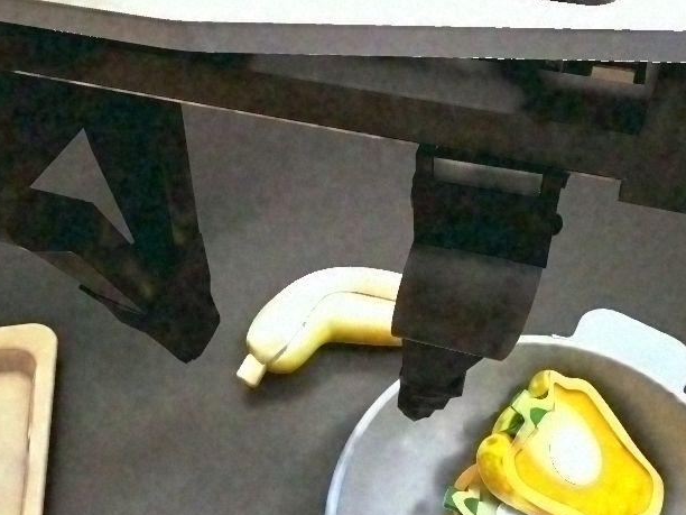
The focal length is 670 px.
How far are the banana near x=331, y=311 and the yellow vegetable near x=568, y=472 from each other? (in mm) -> 109
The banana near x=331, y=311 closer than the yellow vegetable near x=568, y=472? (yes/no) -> No
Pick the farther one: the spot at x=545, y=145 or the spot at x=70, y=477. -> spot at x=70, y=477
